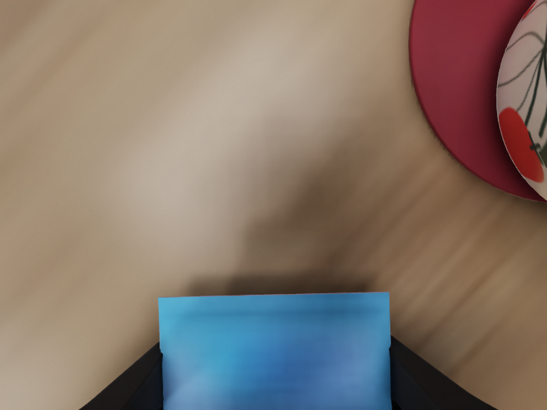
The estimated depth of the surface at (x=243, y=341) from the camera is 101 mm.
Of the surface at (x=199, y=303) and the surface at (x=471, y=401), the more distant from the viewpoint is the surface at (x=199, y=303).
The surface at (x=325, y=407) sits 98 mm from the camera.
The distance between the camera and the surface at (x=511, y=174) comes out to 127 mm.
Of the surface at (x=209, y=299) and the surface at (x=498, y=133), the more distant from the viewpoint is the surface at (x=498, y=133).
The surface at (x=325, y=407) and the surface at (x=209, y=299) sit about 34 mm from each other.
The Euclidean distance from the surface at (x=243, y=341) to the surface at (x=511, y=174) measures 85 mm.
